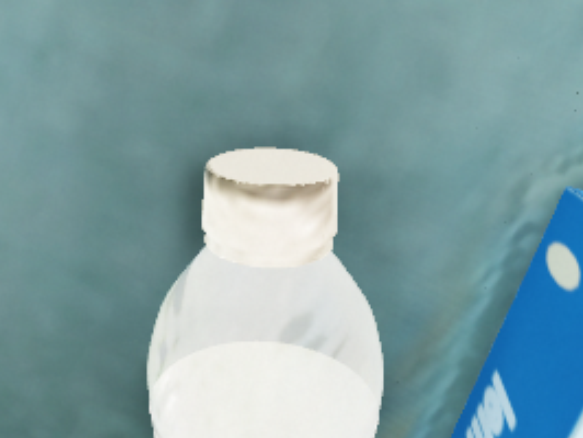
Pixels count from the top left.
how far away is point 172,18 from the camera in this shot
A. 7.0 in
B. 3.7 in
A. 7.0 in
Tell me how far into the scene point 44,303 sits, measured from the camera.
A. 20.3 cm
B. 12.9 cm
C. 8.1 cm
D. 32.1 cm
A. 20.3 cm
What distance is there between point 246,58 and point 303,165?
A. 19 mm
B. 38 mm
B. 38 mm
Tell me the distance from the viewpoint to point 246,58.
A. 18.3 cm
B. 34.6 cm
A. 18.3 cm
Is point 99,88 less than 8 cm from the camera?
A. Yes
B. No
B. No
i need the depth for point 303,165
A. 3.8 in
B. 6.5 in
B. 6.5 in
